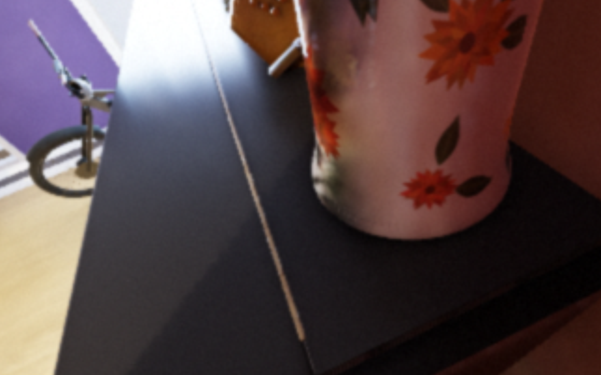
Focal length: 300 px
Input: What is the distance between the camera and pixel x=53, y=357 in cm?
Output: Approximately 169.3 cm.
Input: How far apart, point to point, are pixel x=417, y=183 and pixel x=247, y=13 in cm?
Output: Approximately 32.8 cm.
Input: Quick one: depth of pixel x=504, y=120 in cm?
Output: Approximately 18.5 cm.
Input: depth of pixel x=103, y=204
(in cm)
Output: Approximately 34.5 cm.
